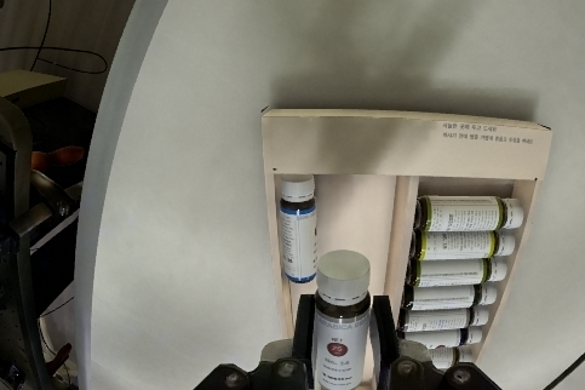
**Question:** how far is the hand from the white bottle at (489, 245) at the finger tips
No need to be exact.
**Answer:** The distance from the fingertips to the white bottle at (489, 245) is 13 cm.

